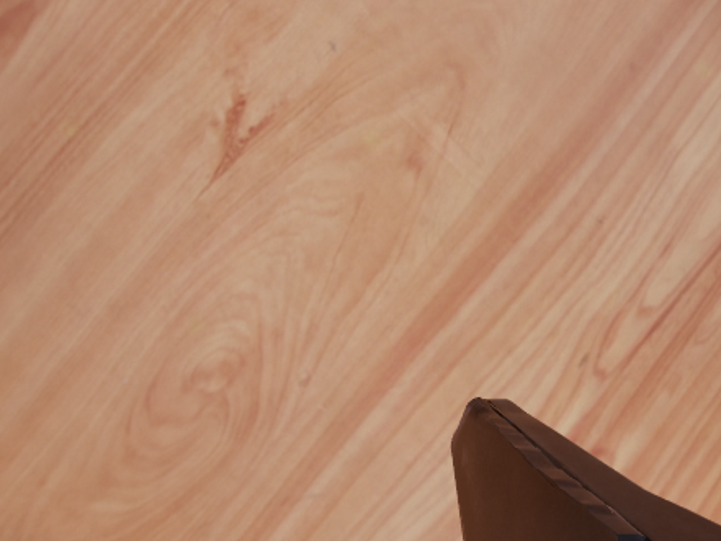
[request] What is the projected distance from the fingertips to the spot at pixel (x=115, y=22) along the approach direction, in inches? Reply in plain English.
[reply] The approach depth from the fingertips to the spot at pixel (x=115, y=22) is about 6.6 in.
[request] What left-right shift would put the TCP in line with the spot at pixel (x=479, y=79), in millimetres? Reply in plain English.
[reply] Lining my fingers up with the spot at pixel (x=479, y=79) takes a sideways move of 78 mm right.
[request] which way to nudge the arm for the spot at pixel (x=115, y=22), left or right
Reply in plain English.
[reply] Horizontally, the spot at pixel (x=115, y=22) is offset from the gripper to the left.
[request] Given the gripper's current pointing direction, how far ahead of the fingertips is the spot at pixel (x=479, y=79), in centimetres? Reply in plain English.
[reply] In the pointing direction, the distance still to close between the jaws and the spot at pixel (x=479, y=79) is 18.3 cm.
